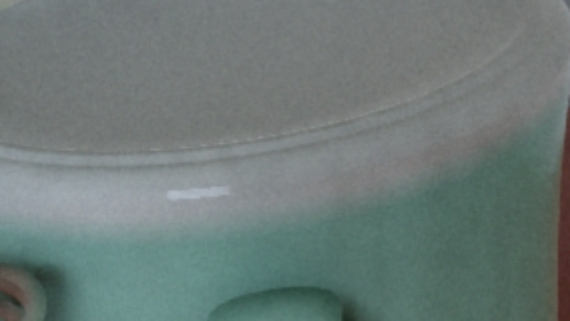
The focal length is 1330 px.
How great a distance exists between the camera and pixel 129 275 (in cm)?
15.6

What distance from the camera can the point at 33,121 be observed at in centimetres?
17.3

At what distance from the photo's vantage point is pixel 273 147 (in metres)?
0.151

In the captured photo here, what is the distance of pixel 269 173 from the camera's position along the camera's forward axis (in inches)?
5.88

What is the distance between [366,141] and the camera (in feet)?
0.499

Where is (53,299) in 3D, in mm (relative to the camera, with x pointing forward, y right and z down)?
(163, -29, 17)

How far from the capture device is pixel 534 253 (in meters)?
0.180

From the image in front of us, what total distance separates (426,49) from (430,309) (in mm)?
36

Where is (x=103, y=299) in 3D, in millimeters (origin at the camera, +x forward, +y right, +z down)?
(160, -22, 17)

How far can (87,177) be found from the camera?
0.152 metres

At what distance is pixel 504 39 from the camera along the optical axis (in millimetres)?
177

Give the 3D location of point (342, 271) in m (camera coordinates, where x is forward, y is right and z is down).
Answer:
(0.158, 0.007, 0.013)

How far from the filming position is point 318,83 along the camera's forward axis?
17.3 centimetres

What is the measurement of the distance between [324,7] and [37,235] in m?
0.066
